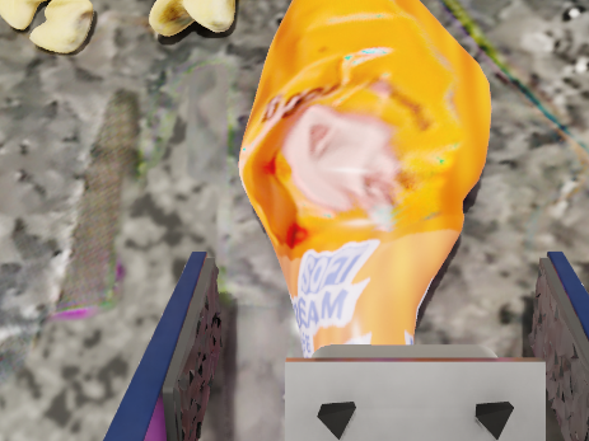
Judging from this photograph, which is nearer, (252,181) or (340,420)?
(340,420)

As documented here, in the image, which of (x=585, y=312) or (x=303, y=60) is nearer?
(x=585, y=312)

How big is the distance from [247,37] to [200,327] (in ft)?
0.353

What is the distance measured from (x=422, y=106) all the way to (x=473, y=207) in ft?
0.121

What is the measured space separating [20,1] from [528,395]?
0.215m

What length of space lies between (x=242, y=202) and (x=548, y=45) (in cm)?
10.5

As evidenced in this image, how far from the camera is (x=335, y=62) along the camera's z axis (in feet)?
0.726

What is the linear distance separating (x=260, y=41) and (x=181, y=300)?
0.335 feet

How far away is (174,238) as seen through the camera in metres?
0.233

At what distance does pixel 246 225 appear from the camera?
232mm

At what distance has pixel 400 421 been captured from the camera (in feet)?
0.275

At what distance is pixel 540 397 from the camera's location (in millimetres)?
83

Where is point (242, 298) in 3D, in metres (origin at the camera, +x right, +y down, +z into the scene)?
(-0.014, 0.022, 0.227)

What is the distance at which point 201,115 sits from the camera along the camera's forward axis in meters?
0.242

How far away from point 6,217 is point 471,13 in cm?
15.1

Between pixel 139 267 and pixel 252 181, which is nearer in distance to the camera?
pixel 252 181

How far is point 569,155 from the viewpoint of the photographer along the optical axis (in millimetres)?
230

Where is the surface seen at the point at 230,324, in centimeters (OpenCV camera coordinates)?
(-1.7, 2.9, 22.6)

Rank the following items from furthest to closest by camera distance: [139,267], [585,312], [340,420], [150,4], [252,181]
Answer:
1. [150,4]
2. [139,267]
3. [252,181]
4. [585,312]
5. [340,420]

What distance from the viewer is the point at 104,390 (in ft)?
0.735

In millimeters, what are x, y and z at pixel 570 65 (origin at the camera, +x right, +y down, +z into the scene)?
(83, -47, 237)

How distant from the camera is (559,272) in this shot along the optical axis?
18.1 cm

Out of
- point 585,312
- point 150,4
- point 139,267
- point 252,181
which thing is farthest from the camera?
point 150,4
